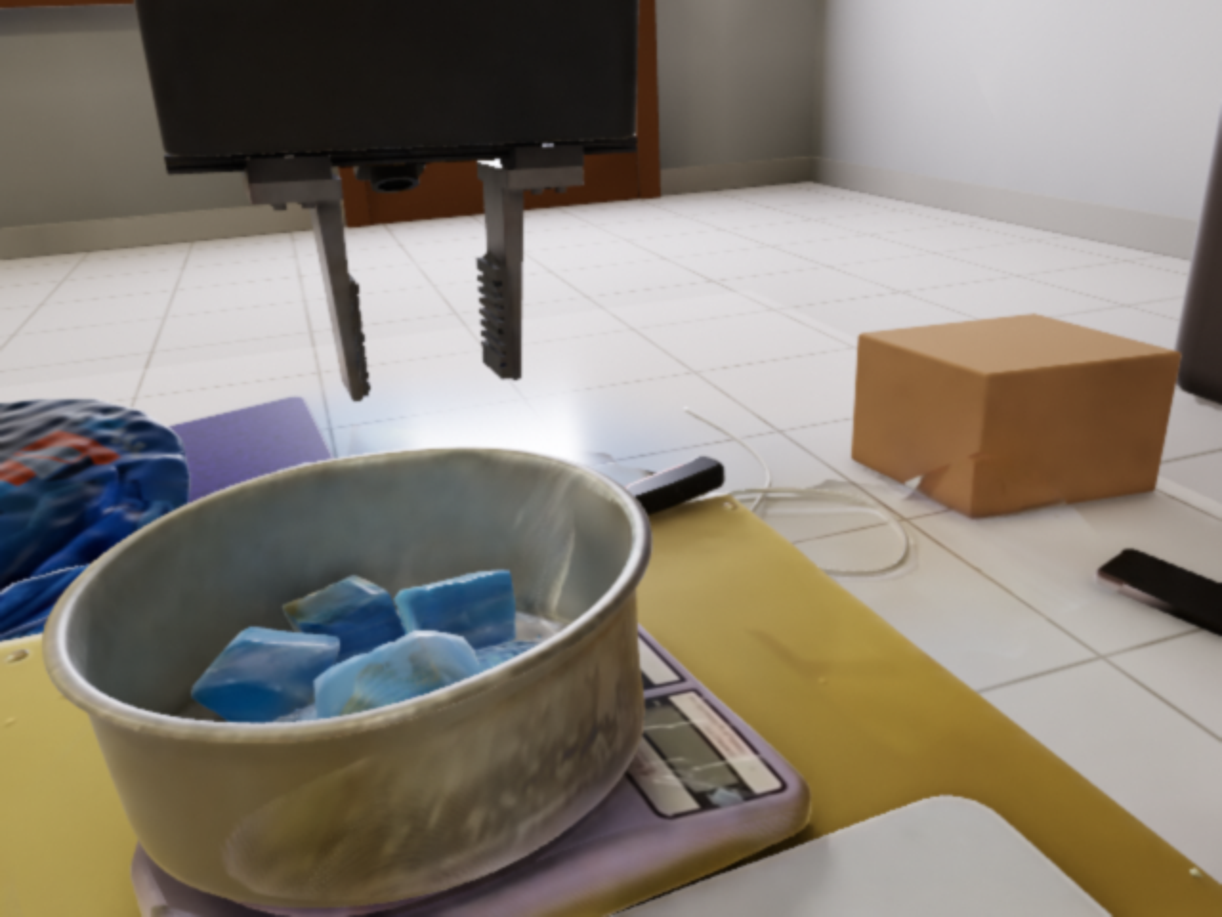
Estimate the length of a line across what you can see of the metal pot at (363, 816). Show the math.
Physical size ≈ 15.9 cm
Edge pixels: (91, 725), (637, 634)
Size in the image = √((637 − 91)² + (725 − 634)²) = 554 px
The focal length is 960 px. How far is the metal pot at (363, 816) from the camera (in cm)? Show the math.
Depth = focal length × physical size / size in the image = 960 × 15.9 / 554 = 27.6 cm
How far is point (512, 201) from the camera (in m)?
0.313
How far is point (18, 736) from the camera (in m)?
0.422
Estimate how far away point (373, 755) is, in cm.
25.4
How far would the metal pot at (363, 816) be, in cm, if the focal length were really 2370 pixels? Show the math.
Depth = focal length × physical size / size in the image = 2370 × 15.9 / 554 = 68.0 cm
